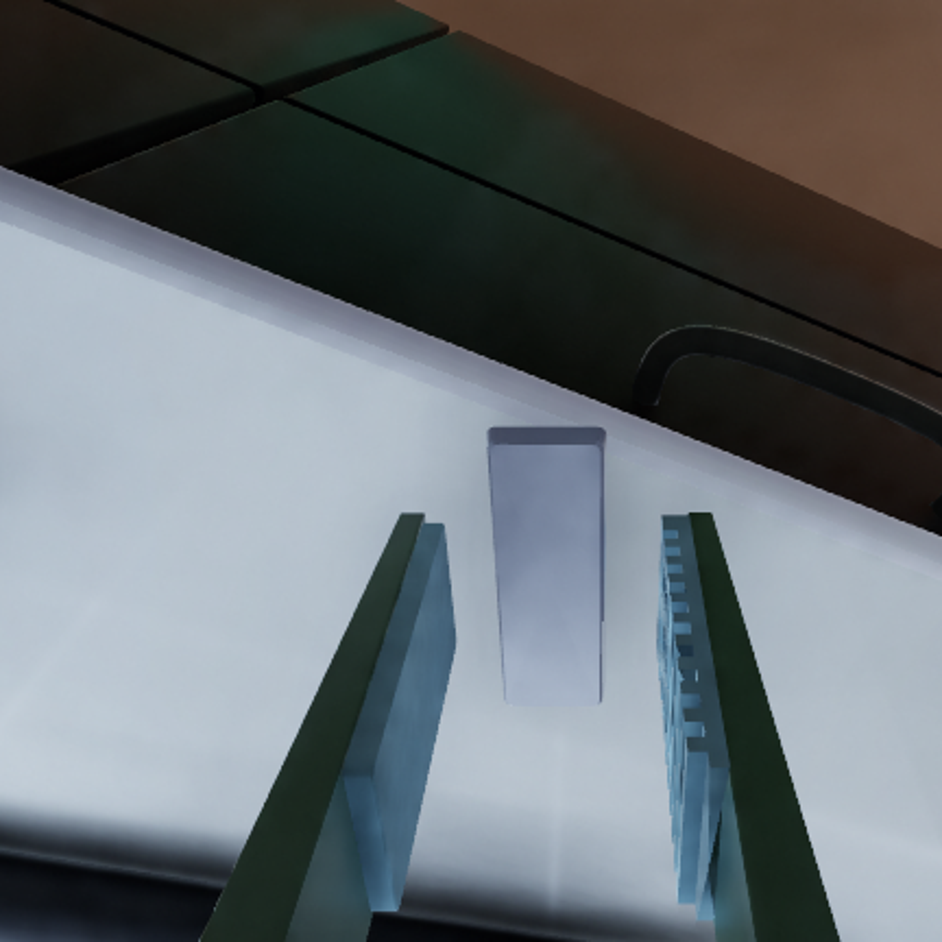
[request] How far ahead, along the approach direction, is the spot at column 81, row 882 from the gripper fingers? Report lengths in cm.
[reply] 0.5 cm.
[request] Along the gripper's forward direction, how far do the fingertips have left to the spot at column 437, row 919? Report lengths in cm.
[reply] 1.0 cm.
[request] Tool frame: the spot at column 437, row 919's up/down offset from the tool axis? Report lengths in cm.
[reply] Down: 9.6 cm.
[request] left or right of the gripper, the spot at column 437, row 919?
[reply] Left.
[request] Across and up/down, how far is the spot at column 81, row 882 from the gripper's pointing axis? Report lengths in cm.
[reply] Left: 9.6 cm, down: 7.7 cm.
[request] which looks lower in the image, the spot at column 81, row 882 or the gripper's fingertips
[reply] The spot at column 81, row 882.
